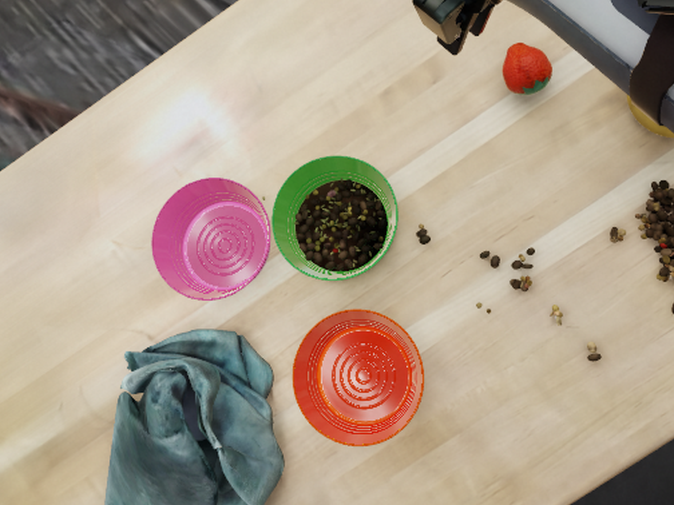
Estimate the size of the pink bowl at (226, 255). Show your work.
Physical span ≈ 11.8 cm
Opposite edges: (210, 177), (210, 300)
Apparent span = 300 − 177 = 123 px
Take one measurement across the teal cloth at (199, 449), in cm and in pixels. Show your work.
Physical span ≈ 16.5 cm
Opposite edges: (112, 438), (284, 460)
Apparent span = √((284 − 112)² + (460 − 438)²) = 173 px
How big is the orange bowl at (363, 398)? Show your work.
Physical span ≈ 12.0 cm
Opposite edges: (358, 308), (358, 446)
Apparent span = 446 − 308 = 138 px
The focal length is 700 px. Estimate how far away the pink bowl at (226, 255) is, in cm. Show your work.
Depth = focal length × physical span ÷ apparent span = 700 × 11.8 ÷ 123 = 67.2 cm
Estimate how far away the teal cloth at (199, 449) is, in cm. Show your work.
Depth = focal length × physical span ÷ apparent span = 700 × 16.5 ÷ 173 = 66.8 cm
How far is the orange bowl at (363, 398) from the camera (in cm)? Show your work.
Depth = focal length × physical span ÷ apparent span = 700 × 12.0 ÷ 138 = 60.9 cm
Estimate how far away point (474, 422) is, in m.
0.644
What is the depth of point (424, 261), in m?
0.676
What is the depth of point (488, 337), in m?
0.654
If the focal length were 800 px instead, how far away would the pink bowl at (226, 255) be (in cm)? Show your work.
Depth = focal length × physical span ÷ apparent span = 800 × 11.8 ÷ 123 = 76.7 cm
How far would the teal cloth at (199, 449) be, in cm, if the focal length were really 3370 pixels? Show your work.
Depth = focal length × physical span ÷ apparent span = 3370 × 16.5 ÷ 173 = 321.4 cm
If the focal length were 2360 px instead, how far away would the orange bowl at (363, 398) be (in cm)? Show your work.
Depth = focal length × physical span ÷ apparent span = 2360 × 12.0 ÷ 138 = 205.2 cm
